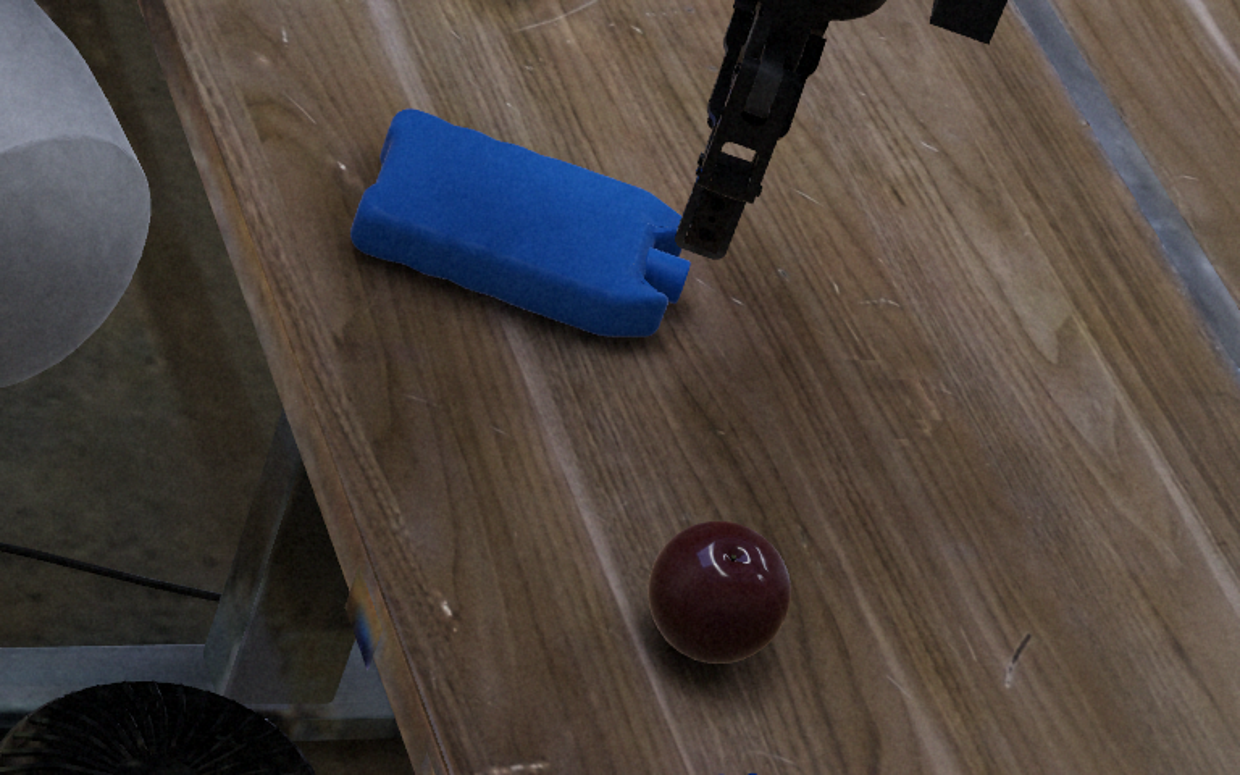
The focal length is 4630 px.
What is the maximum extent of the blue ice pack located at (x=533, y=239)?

0.14 m

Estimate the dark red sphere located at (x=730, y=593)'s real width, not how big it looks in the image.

0.05 m

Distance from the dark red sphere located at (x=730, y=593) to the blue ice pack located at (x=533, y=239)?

0.24 m

